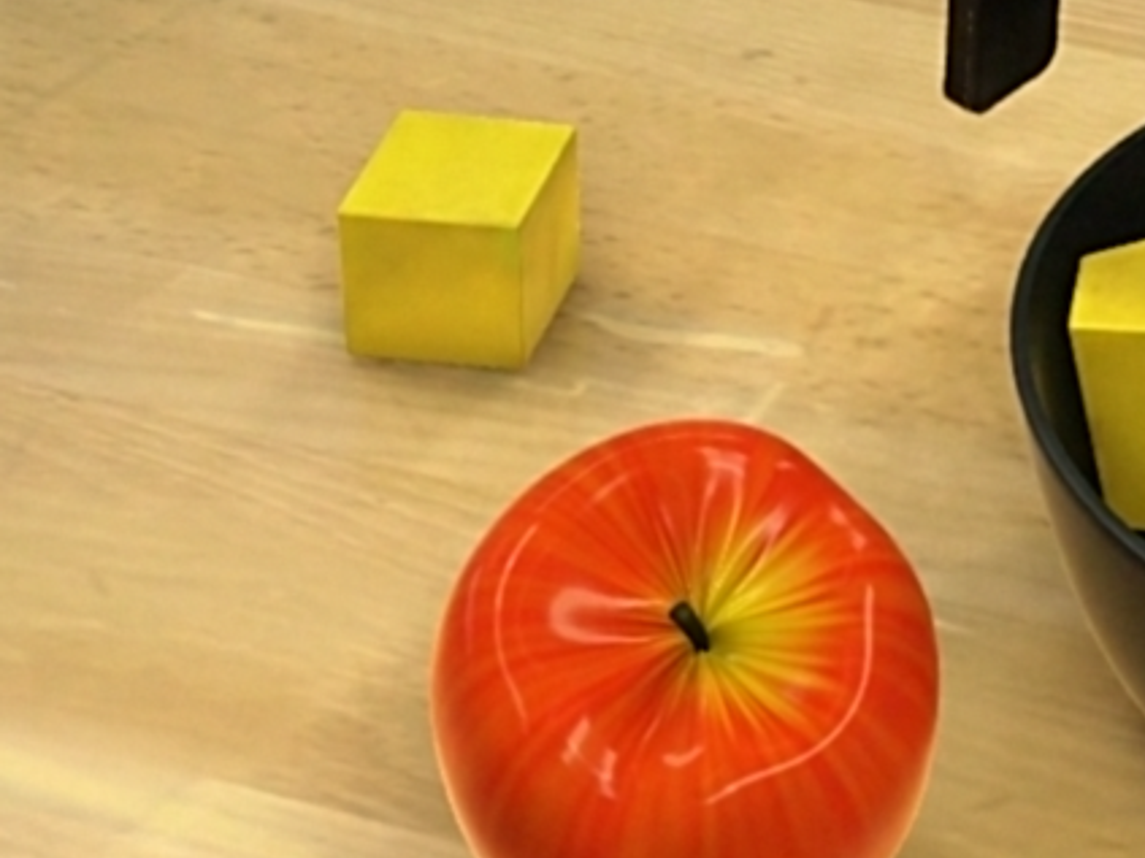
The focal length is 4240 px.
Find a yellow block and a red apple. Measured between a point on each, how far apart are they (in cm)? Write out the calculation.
Yellow block: at (496, 258), depth ≈ 77.0 cm
Red apple: at (761, 705), depth ≈ 62.6 cm
Offset in the image plane ≈ 10.0 cm
Depth offset = 77.0 − 62.6 = 14.4 cm
Straight-line distance = √(offset in the image plane² + depth offset²) = √(10.0² + 14.4²) = 17.5 cm
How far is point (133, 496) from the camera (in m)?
0.761
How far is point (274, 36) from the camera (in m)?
0.862
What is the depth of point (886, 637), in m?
0.628
